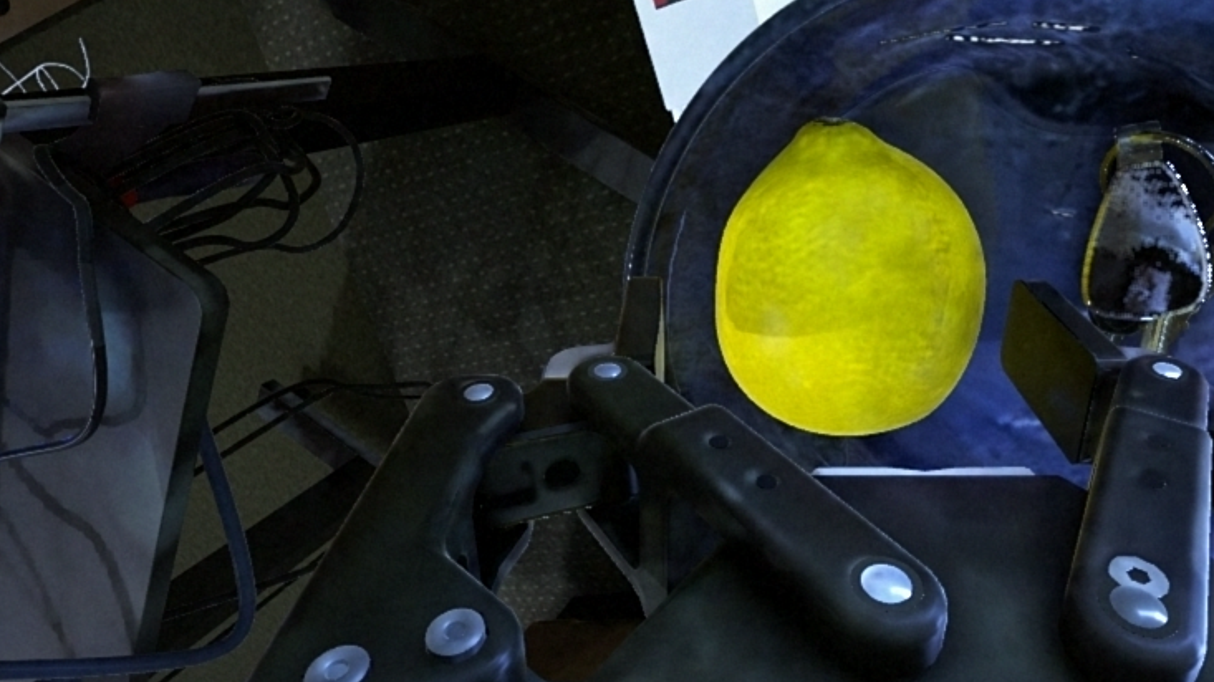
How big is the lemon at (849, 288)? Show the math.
Real size ≈ 6.6 cm
Edges: (773, 415), (924, 165)
Size in pixels = √((924 − 773)² + (415 − 165)²) = 292 px
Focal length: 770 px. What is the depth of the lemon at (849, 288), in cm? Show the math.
Depth = focal length × real size ÷ size in pixels = 770 × 6.6 ÷ 292 = 17.4 cm
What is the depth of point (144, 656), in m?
0.514
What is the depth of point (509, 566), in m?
0.114
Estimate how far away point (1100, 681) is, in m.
0.070
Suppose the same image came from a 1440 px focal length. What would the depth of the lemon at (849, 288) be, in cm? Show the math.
Depth = focal length × real size ÷ size in pixels = 1440 × 6.6 ÷ 292 = 32.5 cm
